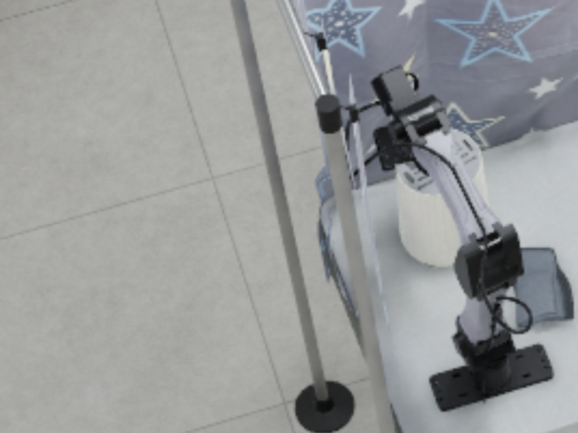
- Identify whichever of the point at 253,162 and the point at 447,274 lies farther from the camera.
- the point at 253,162
- Which one's further back, the point at 139,35 or the point at 548,382?
- the point at 139,35
- Need depth of the point at 473,421 from the camera.
- around 4.38 metres
- distance camera the point at 300,278
- around 4.94 metres
- Work out how far the point at 156,291 is from the camera's viewpoint.
- around 5.53 metres
